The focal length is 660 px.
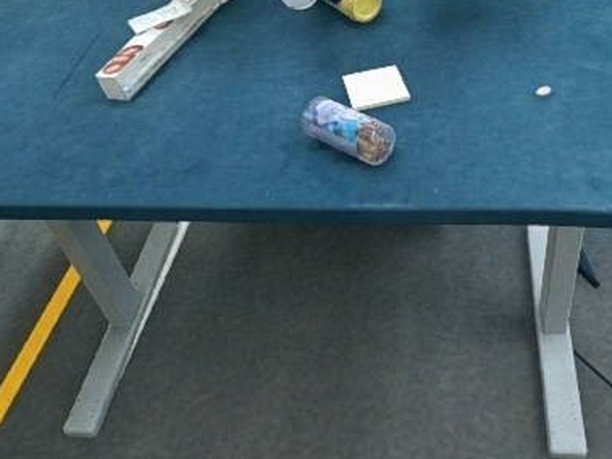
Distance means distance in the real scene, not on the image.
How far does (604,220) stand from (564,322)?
738 millimetres

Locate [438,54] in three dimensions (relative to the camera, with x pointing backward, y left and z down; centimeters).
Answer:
(-93.9, -19.3, -25.6)

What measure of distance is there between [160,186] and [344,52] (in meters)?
0.349

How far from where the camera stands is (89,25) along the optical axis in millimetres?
1171

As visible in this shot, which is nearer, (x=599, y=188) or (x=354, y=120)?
(x=599, y=188)

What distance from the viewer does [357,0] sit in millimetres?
993

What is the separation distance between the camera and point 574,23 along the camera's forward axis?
3.072ft

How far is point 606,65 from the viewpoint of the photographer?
0.855 metres

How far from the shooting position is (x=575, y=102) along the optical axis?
2.666ft

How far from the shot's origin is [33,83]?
1063 millimetres

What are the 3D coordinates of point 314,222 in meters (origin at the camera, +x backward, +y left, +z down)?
(-0.781, -0.010, -0.009)

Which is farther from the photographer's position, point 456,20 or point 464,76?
point 456,20

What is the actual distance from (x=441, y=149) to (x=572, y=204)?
17.3cm

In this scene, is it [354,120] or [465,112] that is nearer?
[354,120]

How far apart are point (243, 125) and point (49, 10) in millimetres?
573

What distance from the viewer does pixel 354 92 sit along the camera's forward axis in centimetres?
89.3

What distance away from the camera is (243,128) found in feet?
2.925

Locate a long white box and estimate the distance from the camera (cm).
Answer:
(115, 71), 95.8 cm

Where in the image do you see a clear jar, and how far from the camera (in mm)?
(377,138), 760 mm
